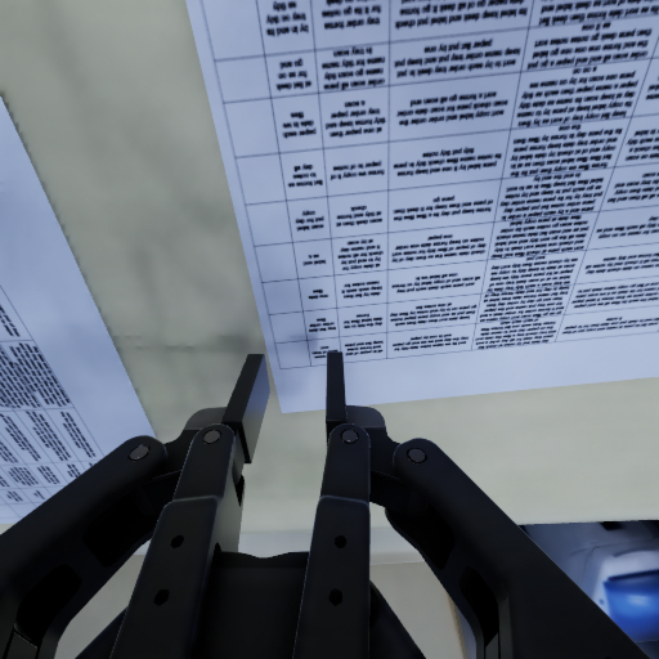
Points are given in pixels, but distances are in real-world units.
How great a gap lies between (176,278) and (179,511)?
9.7 centimetres

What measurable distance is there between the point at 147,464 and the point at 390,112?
13.2 centimetres

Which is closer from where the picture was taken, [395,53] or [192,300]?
[395,53]

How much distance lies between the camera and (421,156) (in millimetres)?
112

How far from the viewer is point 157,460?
3.23 inches

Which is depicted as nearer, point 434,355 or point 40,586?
point 40,586

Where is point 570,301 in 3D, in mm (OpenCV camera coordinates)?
(115, -13, 145)

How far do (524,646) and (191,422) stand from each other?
0.09 m

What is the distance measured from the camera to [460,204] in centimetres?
12.1

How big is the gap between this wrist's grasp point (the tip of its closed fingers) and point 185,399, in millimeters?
76

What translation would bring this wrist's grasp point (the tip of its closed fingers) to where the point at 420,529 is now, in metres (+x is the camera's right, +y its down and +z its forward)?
(0.040, 0.038, -0.046)

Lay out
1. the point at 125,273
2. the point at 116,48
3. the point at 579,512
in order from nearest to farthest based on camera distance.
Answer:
the point at 116,48
the point at 125,273
the point at 579,512

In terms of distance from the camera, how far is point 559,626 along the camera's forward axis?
0.05m

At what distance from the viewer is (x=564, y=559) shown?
110.2 centimetres

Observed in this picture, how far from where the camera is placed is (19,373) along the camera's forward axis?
0.15m

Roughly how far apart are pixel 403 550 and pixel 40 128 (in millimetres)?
1216

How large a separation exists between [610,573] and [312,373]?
142.4 cm

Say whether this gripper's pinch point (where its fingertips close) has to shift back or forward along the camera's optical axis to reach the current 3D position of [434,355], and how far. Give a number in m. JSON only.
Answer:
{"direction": "forward", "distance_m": 0.025}

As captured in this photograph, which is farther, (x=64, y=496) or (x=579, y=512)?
(x=579, y=512)

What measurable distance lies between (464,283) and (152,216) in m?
0.13

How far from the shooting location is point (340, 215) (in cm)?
12.1

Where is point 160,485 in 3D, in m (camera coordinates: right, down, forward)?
(-0.046, 0.043, 0.084)

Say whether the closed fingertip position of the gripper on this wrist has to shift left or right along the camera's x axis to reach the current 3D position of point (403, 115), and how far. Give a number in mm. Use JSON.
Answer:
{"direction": "right", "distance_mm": 40}

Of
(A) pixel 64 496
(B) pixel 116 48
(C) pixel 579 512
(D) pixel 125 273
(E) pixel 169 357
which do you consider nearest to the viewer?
(A) pixel 64 496

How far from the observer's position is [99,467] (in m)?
0.08

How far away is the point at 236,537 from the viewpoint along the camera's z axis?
0.278ft

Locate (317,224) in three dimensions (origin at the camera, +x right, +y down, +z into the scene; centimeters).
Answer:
(-0.5, -4.2, 12.2)
